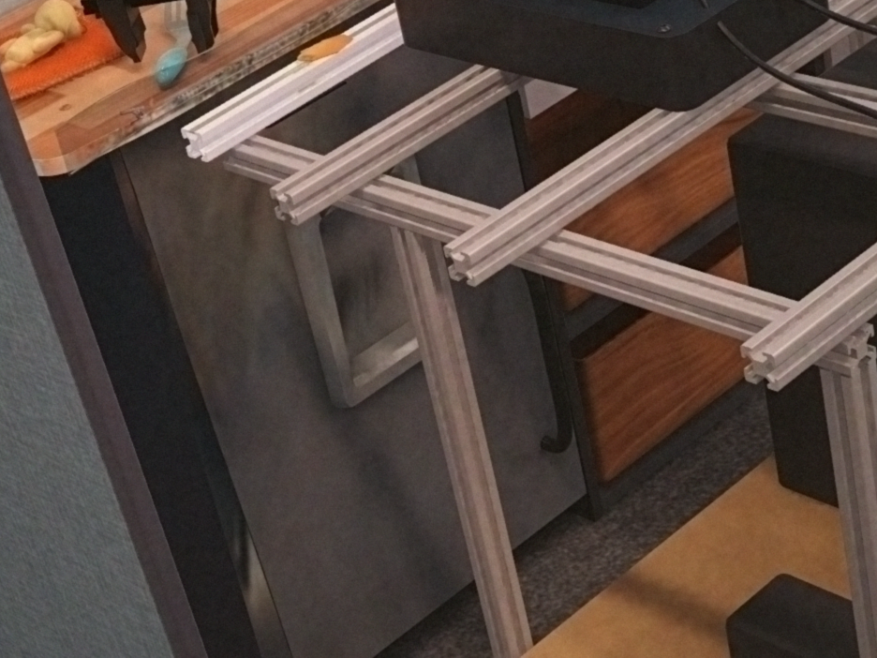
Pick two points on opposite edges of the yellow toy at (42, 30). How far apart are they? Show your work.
Physical size: about 5.8 cm
Edges: (0, 53), (75, 13)
Apparent size = sqrt((75 - 0)^2 + (53 - 13)^2) = 85 px
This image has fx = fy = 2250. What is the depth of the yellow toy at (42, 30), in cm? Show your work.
Depth = focal length * physical size / apparent size = 2250 * 5.8 / 85 = 153.5 cm
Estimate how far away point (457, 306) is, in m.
1.640
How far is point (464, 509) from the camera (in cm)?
137.0
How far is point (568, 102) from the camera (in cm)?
199.5
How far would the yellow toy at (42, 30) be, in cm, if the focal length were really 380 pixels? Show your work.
Depth = focal length * physical size / apparent size = 380 * 5.8 / 85 = 25.9 cm
